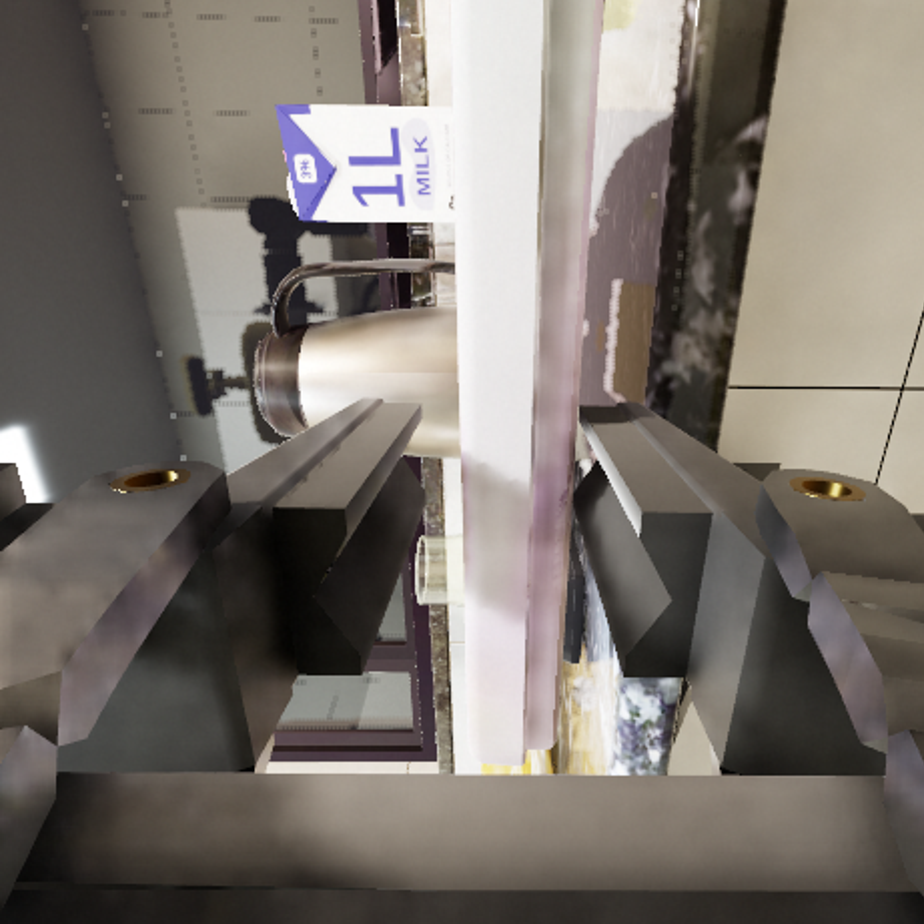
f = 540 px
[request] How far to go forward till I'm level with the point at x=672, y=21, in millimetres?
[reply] ~51 millimetres
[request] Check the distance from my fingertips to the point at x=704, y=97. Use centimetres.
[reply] ~9.2 centimetres
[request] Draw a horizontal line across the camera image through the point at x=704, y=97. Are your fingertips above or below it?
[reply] below
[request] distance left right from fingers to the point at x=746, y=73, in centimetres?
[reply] right: 5.4 centimetres
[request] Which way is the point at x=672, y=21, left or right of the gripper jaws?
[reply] right
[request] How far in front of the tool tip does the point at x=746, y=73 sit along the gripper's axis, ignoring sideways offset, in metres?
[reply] ~0.036 metres
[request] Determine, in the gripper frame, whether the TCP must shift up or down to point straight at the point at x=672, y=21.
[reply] up
